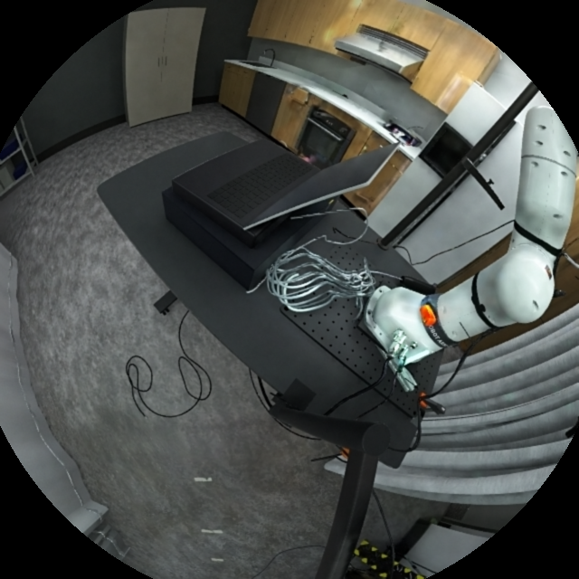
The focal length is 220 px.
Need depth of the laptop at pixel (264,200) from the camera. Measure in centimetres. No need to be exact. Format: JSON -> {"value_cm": 43}
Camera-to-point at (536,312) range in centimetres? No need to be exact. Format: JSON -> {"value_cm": 15}
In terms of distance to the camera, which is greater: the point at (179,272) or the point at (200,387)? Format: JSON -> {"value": "point at (200,387)"}
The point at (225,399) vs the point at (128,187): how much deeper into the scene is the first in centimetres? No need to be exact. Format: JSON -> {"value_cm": 59}
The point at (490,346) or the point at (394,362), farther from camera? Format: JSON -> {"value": "point at (490,346)"}
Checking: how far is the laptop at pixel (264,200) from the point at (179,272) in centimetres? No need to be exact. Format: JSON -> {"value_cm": 24}
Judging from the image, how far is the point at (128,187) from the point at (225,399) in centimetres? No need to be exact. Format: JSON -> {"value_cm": 110}
